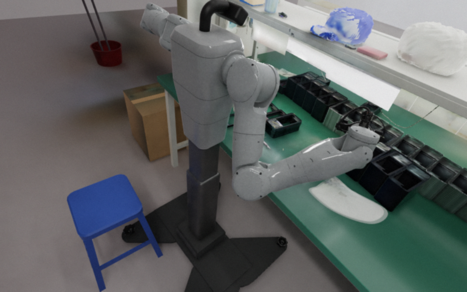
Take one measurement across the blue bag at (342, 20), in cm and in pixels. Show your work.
True size ~ 14.3 cm
Edge pixels: (338, 41), (346, 6)
Size in the image = sqrt((346 - 338)**2 + (41 - 6)**2) = 36 px
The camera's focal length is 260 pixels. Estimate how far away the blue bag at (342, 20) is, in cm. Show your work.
Depth = focal length * true size / size in the image = 260 * 14.3 / 36 = 103.3 cm
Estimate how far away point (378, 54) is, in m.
0.915
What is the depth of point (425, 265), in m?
0.812
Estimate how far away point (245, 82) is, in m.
0.668
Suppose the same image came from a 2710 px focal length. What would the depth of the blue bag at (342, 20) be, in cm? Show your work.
Depth = focal length * true size / size in the image = 2710 * 14.3 / 36 = 1076.5 cm
